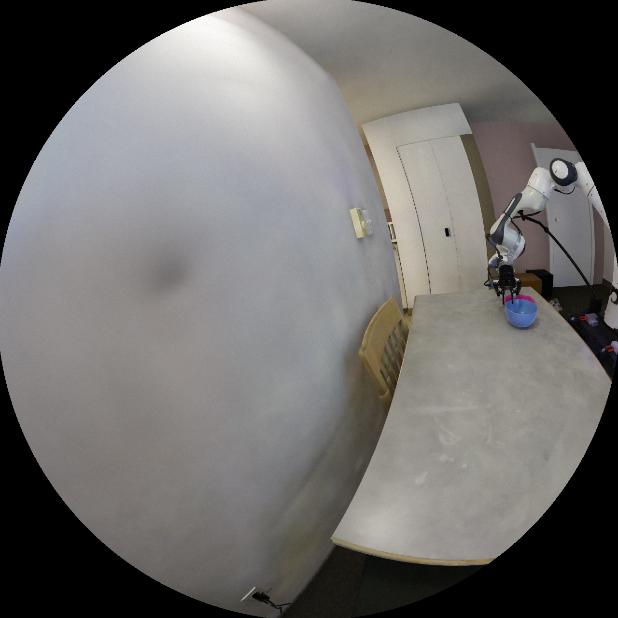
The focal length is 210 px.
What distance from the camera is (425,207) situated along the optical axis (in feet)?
6.27

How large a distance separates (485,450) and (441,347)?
1.390ft

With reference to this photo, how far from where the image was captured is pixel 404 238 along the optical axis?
218.2 centimetres

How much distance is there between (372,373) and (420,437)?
0.23 m

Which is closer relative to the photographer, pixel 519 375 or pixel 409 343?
pixel 519 375

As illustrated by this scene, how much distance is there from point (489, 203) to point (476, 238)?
442 millimetres

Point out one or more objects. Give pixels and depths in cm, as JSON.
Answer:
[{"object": "wooden chair", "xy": [390, 311], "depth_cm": 81.4}, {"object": "blue bowl", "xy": [519, 309], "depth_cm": 58.5}, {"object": "closet door", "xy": [457, 212], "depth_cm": 174.0}]

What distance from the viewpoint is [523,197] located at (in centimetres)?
44.6

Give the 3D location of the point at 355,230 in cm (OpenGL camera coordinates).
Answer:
(17.2, 29.4, -75.1)

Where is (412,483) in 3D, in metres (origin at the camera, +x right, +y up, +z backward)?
(0.199, -0.337, -0.284)

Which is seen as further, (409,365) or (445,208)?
(445,208)

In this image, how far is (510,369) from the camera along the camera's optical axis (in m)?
0.41

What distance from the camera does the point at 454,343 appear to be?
63.9 centimetres

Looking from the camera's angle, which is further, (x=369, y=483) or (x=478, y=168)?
(x=478, y=168)

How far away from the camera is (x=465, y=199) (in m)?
1.63

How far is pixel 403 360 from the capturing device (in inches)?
26.07

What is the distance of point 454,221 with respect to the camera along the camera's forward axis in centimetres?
180.3

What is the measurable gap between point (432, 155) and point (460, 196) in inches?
20.65
